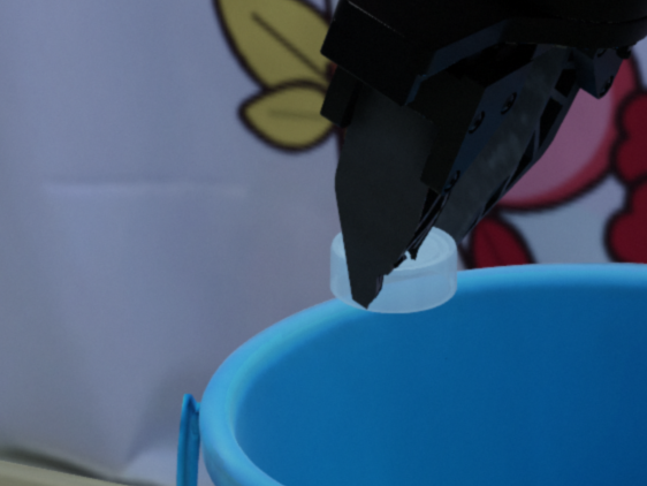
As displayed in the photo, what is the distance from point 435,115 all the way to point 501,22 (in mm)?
30

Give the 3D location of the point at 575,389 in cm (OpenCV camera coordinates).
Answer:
(7.8, 4.5, 95.2)

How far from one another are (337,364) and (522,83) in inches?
8.37

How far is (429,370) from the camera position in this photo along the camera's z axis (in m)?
0.939

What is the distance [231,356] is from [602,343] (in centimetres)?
12.9

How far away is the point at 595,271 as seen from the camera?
945mm

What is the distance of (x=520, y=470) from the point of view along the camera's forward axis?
3.134 feet

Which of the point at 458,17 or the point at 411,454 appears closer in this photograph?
the point at 458,17

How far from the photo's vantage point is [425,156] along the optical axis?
0.726m

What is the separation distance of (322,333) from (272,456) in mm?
44

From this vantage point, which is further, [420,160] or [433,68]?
[420,160]

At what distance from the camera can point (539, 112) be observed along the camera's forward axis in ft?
2.537

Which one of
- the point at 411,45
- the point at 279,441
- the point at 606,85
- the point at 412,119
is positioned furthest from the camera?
the point at 279,441

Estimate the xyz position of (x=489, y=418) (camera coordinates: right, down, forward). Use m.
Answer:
(0.051, 0.054, 0.950)

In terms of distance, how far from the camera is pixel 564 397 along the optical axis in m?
0.952

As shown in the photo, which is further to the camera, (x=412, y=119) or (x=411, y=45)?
(x=412, y=119)

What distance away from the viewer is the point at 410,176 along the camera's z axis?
732 mm

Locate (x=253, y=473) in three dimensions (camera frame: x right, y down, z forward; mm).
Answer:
(-18, 61, 812)

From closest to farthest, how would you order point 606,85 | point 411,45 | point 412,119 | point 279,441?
point 411,45, point 412,119, point 606,85, point 279,441

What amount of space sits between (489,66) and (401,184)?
40 millimetres

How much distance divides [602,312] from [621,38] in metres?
0.238

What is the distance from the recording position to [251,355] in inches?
34.94

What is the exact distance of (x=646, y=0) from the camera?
2.349 ft
